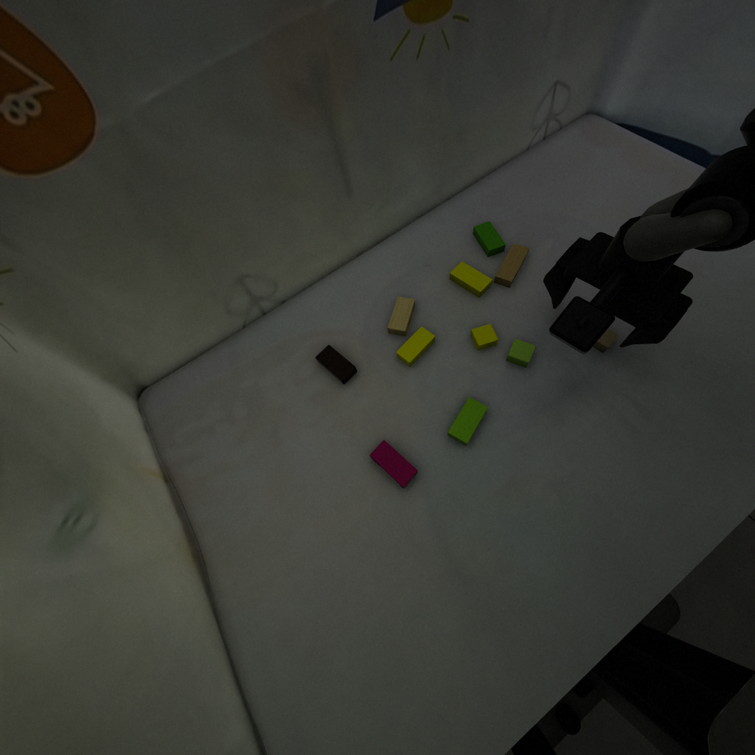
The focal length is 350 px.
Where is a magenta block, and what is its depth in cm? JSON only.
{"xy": [405, 470], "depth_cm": 41.2}
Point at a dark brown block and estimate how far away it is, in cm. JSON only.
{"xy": [331, 360], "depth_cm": 48.9}
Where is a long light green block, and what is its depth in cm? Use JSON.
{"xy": [464, 422], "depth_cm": 42.7}
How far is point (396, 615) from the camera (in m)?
0.367
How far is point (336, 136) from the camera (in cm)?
42.7
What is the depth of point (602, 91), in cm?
61.7
